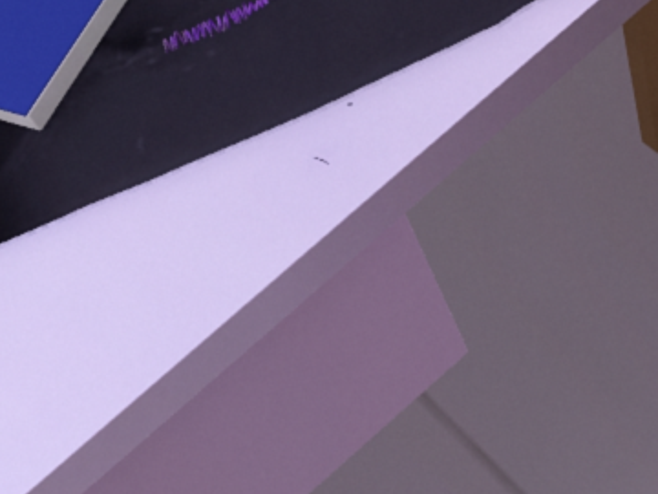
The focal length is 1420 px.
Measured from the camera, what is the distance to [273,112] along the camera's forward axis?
38.9 centimetres

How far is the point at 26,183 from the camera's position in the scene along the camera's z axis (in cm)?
40.1

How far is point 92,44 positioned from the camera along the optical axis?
417 mm

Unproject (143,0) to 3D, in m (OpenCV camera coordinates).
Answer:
(-0.055, -0.074, 0.424)

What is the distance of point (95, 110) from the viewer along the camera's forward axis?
16.05 inches

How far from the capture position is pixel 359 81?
38.6 centimetres

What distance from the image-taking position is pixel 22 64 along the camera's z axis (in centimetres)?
41.1

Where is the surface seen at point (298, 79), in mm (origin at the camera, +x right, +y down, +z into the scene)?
(-8, -46, 392)

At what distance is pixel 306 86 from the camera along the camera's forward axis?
0.39 meters

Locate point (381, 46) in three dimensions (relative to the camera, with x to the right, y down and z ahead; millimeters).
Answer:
(14, -55, 390)

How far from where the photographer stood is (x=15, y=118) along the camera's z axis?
0.41 metres

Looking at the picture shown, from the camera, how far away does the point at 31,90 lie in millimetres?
405
